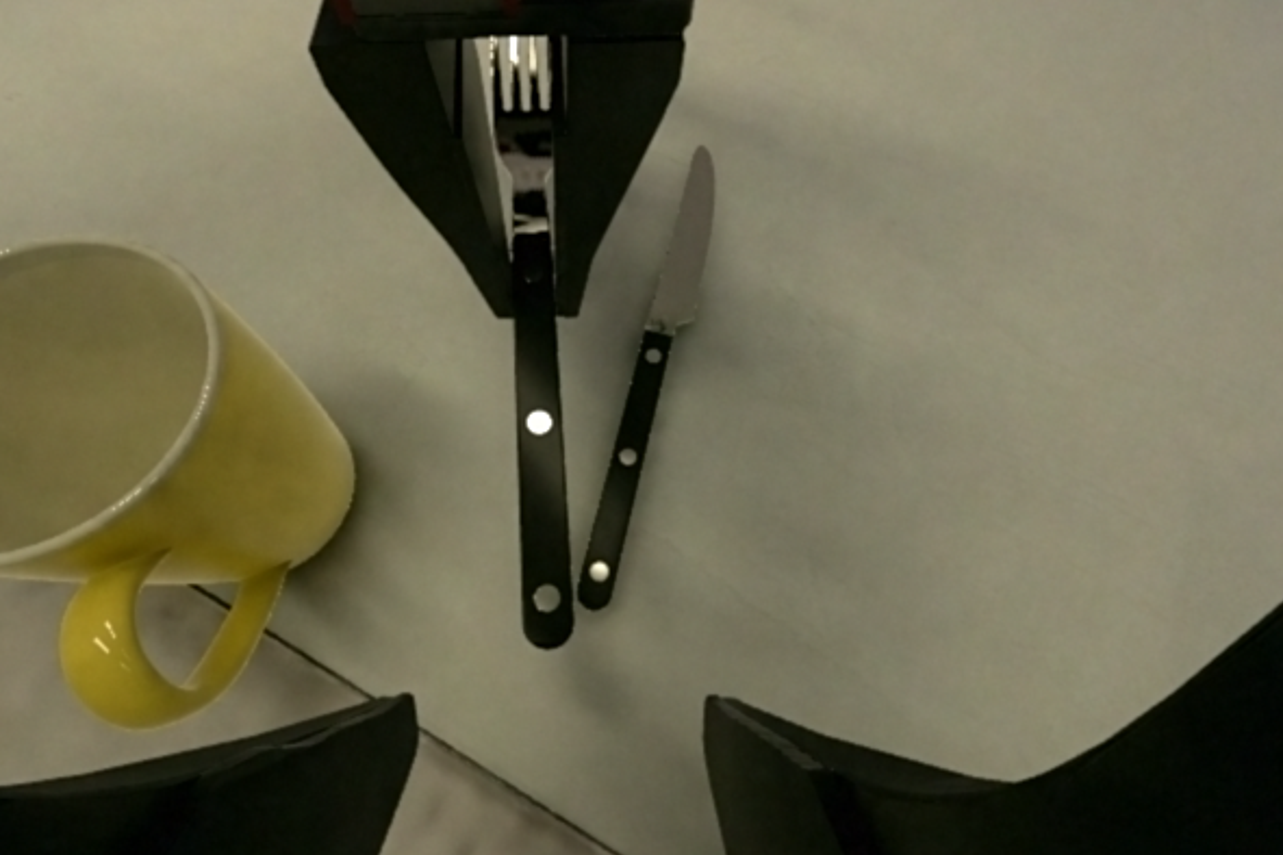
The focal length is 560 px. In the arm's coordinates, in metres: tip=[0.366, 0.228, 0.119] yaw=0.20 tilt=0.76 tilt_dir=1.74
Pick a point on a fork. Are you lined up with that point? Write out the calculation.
Fork: pixel (539, 519)
Spot straight below the gripper: (573, 665)
Gap right in the image ≈ -0.007 m
Gap up in the image ≈ 0.039 m
Image right, in the arm's axes = (cos(yaw), sin(yaw)) = (cos(0.20), sin(0.20)) = (0.980, 0.199)
Image up, in the arm's axes = (-sin(yaw), cos(yaw)) = (-0.199, 0.980)
Move = gap right · image right + gap up · image up = -0.007 · (0.980, 0.199) + 0.039 · (-0.199, 0.980) = (-0.015, 0.037) m
Goal = tip + move = (0.366, 0.228) + (-0.015, 0.037) = (0.351, 0.265) m
Length of the move = √((-0.015)² + 0.037²) = 0.040 m
Lined up (within 0.02 m)? 0.040 ≥ 0.02, so no
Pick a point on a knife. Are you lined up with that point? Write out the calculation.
Knife: pixel (641, 409)
Spot straight below the gripper: (573, 665)
Gap right in the image ≈ 0.026 m
Gap up in the image ≈ 0.097 m
Image right, in the arm's axes = (cos(yaw), sin(yaw)) = (cos(0.20), sin(0.20)) = (0.980, 0.199)
Image up, in the arm's axes = (-sin(yaw), cos(yaw)) = (-0.199, 0.980)
Move = gap right · image right + gap up · image up = 0.026 · (0.980, 0.199) + 0.097 · (-0.199, 0.980) = (0.006, 0.100) m
Goal = tip + move = (0.366, 0.228) + (0.006, 0.100) = (0.372, 0.328) m
Length of the move = √(0.006² + 0.100²) = 0.100 m
Lined up (within 0.02 m)? 0.100 ≥ 0.02, so no
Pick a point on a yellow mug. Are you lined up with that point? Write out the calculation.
Yellow mug: pixel (218, 463)
Spot straight below the gripper: (573, 665)
Gap right in the image ≈ -0.082 m
Gap up in the image ≈ 0.049 m
Image right, in the arm's axes = (cos(yaw), sin(yaw)) = (cos(0.20), sin(0.20)) = (0.980, 0.199)
Image up, in the arm's axes = (-sin(yaw), cos(yaw)) = (-0.199, 0.980)
Move = gap right · image right + gap up · image up = -0.082 · (0.980, 0.199) + 0.049 · (-0.199, 0.980) = (-0.090, 0.032) m
Goal = tip + move = (0.366, 0.228) + (-0.090, 0.032) = (0.276, 0.260) m
Length of the move = √((-0.090)² + 0.032²) = 0.096 m
Lined up (within 0.02 m)? 0.096 ≥ 0.02, so no
